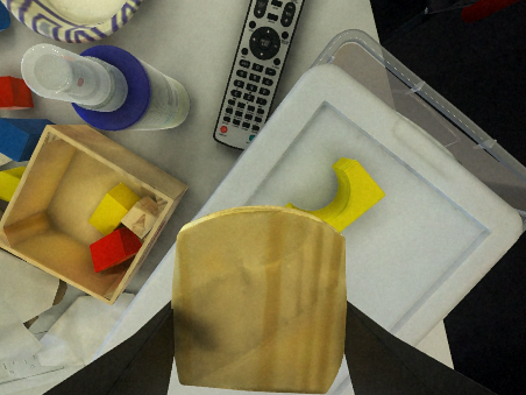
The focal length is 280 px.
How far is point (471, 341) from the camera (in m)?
1.206
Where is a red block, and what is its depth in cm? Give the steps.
Pixel: (7, 94)
Edge pixels: (4, 75), (7, 109)
Apparent span = sqrt((7 - 4)^2 + (109 - 75)^2) = 34 px
Real span: about 3.2 cm
Depth = focal length * real span / apparent span = 280 * 3.2 / 34 = 26.4 cm
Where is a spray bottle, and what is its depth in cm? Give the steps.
Pixel: (130, 84)
Edge pixels: (126, 130), (139, 58)
Apparent span = sqrt((139 - 126)^2 + (130 - 58)^2) = 73 px
Real span: about 4.4 cm
Depth = focal length * real span / apparent span = 280 * 4.4 / 73 = 16.9 cm
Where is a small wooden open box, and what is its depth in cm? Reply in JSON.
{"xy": [38, 199], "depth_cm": 30.0}
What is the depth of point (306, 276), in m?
0.101
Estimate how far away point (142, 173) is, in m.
0.277
